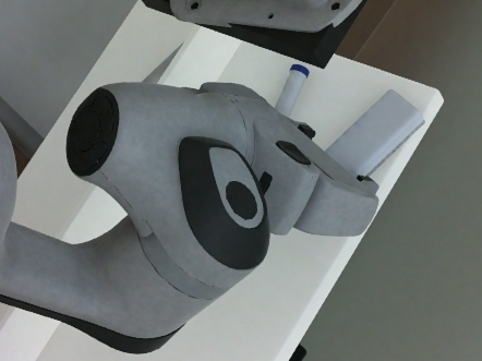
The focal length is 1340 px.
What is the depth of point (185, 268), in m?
0.998
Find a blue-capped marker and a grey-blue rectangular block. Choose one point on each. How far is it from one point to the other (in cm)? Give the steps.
Blue-capped marker: pixel (301, 72), depth ≈ 130.2 cm
Grey-blue rectangular block: pixel (354, 146), depth ≈ 123.1 cm
Offset in the image plane ≈ 8.7 cm
Depth offset = 130.2 - 123.1 = 7.1 cm
Straight-line distance = √(offset in the image plane² + depth offset²) = √(8.7² + 7.1²) = 11.2 cm
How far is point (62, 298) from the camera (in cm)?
102.1
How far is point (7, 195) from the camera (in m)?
0.881
